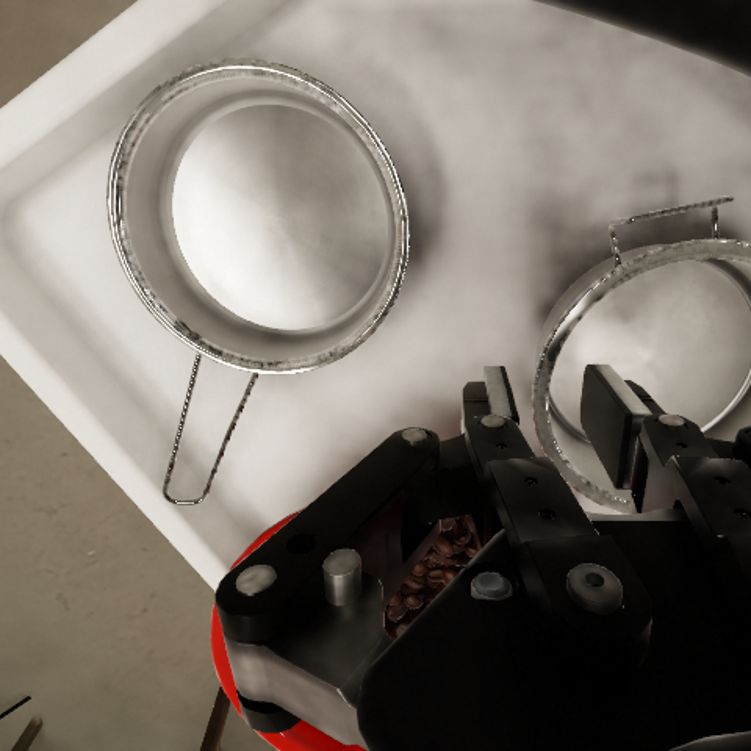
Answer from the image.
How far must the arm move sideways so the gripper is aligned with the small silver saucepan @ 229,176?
Looks like 108 millimeters to the left.
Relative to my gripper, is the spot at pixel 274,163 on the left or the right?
Confirmed: left.
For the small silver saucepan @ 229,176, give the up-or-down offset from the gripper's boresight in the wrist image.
Go 63 millimeters up.
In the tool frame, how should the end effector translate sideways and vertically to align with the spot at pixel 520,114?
Move the gripper 6 millimeters to the left and 83 millimeters up.
